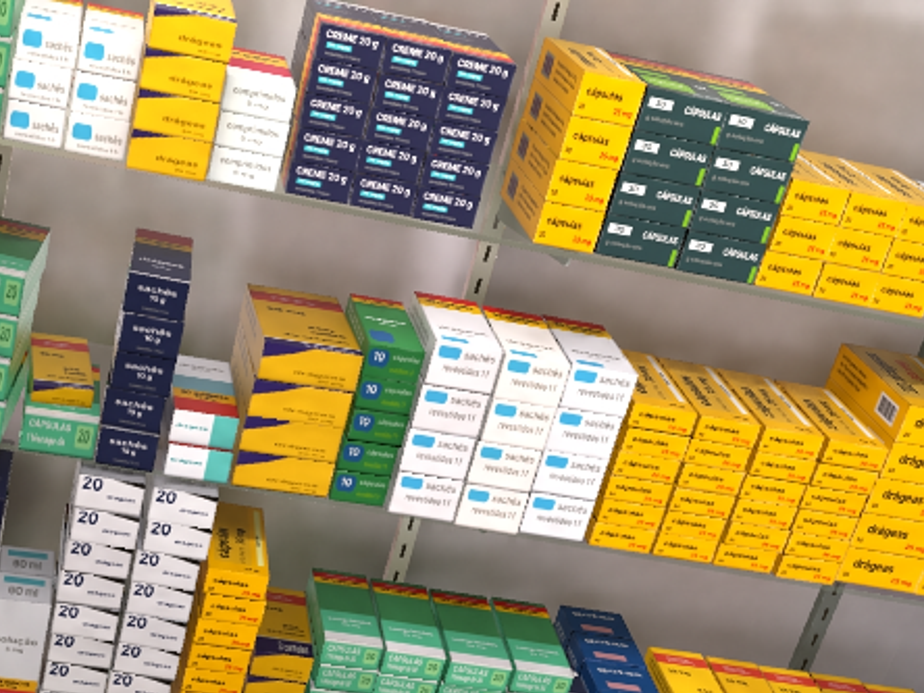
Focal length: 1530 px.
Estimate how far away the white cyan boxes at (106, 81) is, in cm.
110.4
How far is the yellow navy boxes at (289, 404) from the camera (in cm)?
136.1
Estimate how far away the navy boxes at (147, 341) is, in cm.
126.1
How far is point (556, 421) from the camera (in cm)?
126.7
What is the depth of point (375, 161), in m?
1.168
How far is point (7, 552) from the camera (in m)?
1.351
